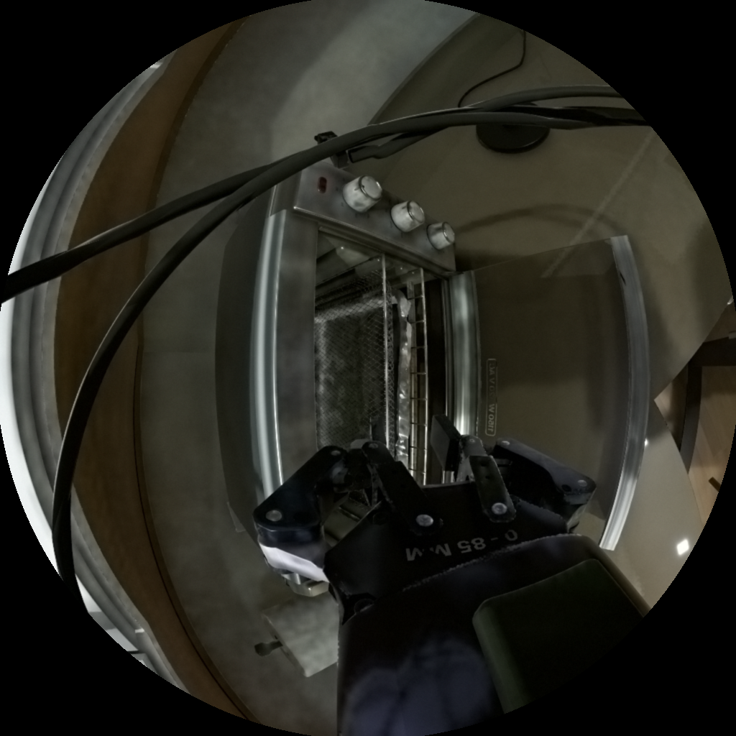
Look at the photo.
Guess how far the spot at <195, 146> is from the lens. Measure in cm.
24.8 cm or so.
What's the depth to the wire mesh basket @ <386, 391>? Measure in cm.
About 25.3 cm from the camera.
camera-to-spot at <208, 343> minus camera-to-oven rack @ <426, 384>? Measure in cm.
Roughly 32.3 cm farther from the camera.
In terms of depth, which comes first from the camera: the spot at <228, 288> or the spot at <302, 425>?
The spot at <302, 425>.
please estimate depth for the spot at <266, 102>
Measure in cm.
Depth: 24.2 cm.
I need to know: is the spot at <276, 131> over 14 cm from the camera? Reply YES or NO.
YES
